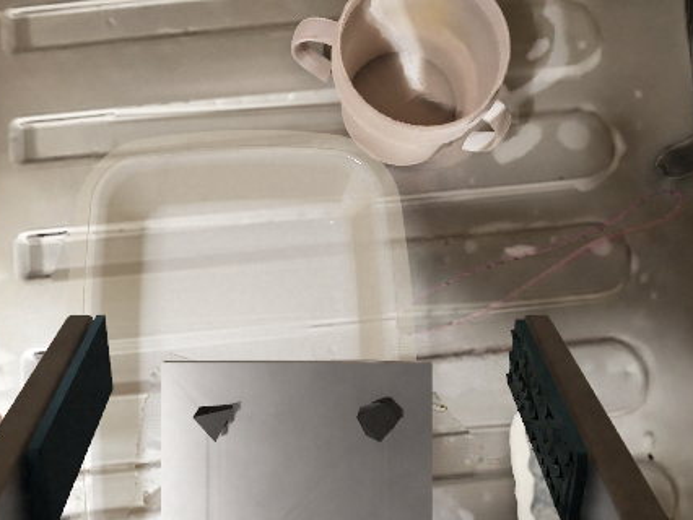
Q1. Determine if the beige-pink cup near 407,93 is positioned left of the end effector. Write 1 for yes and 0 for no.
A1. 0

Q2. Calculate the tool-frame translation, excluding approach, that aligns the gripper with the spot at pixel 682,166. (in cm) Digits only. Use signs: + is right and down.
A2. [20.0, 3.8]

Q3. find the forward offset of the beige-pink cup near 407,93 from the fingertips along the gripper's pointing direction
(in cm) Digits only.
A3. 29.7

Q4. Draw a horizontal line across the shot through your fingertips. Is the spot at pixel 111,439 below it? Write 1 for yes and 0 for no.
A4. 1

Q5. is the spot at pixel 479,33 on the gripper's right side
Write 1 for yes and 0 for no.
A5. 1

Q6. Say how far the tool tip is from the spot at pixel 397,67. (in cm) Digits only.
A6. 30.8

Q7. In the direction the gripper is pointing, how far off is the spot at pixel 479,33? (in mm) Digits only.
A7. 250

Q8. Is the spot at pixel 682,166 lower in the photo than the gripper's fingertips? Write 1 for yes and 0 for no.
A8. 0

